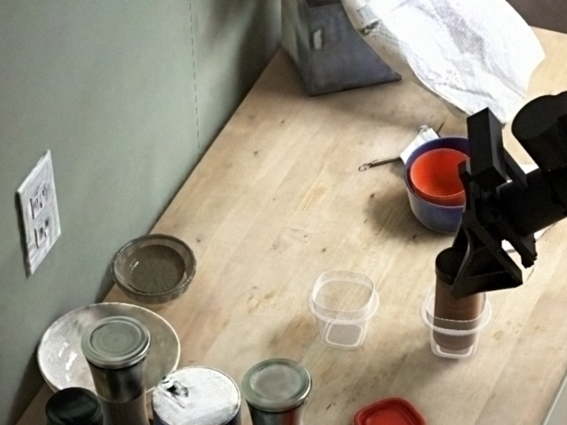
Report the point-to-point distance between the clear lunchbox at pixel <347, 306> and the grey salt grinder at pixel <274, 408>.
A. 0.3m
B. 0.4m
B.
Wider than 0.14m? I mean the small round dish at pixel <160, 274>.
A. Yes
B. No
B.
Who's farther from the camera here, the clear lunchbox at pixel <347, 306> or the grey salt grinder at pixel <274, 408>?
A. the grey salt grinder
B. the clear lunchbox
B.
